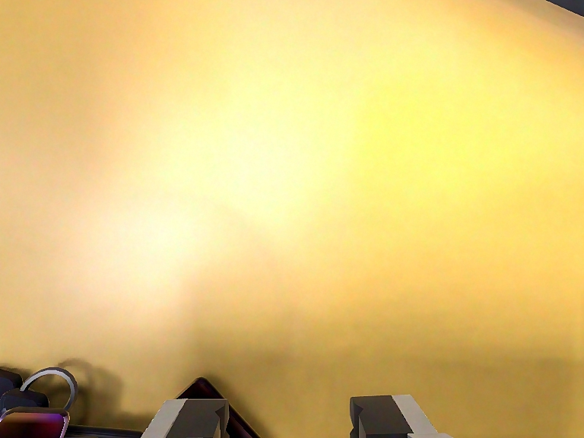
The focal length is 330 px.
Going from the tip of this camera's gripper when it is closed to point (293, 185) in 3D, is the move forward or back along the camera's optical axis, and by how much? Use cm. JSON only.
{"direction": "forward", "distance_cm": 5.8}

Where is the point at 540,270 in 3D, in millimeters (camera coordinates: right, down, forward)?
(107, 22, 144)

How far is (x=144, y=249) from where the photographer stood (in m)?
0.142

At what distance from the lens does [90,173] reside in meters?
0.142

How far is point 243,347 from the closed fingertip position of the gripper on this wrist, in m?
0.061

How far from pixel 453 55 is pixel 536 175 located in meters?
0.063

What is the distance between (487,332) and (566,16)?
0.140 meters

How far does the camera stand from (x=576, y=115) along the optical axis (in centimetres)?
14.4

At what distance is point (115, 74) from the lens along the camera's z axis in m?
0.142

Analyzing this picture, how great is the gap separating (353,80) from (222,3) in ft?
0.214

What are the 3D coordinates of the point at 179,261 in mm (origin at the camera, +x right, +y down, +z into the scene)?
(-48, 18, 142)

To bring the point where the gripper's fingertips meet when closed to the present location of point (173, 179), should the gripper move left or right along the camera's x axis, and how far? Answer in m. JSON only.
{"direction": "left", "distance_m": 0.050}

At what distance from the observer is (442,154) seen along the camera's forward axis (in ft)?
0.470

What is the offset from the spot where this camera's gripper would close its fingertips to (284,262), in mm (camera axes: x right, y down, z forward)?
(-3, -33, 58)

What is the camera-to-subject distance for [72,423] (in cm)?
14.2

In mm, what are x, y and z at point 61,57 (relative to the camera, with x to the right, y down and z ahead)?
(-98, -69, 142)

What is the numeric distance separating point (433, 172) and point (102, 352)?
161 mm

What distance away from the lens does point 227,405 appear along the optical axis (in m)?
0.082

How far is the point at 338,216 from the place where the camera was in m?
0.143

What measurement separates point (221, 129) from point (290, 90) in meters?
0.034

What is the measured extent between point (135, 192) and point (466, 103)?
0.481ft

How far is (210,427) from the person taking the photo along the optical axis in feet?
0.226
